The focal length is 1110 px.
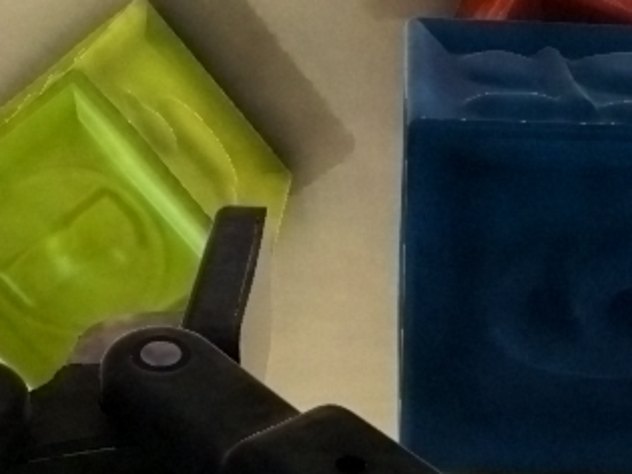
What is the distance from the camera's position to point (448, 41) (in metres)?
0.182

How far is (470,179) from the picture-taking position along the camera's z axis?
14.5 cm

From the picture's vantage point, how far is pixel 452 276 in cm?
15.1

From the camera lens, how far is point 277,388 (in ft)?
0.943

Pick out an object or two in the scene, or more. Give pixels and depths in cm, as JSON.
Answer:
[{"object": "blue cube", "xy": [626, 280], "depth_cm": 14.7}]

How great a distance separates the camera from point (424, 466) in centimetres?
8.9

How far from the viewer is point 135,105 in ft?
0.711

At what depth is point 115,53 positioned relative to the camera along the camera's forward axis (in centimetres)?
21.7

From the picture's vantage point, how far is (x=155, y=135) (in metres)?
0.215
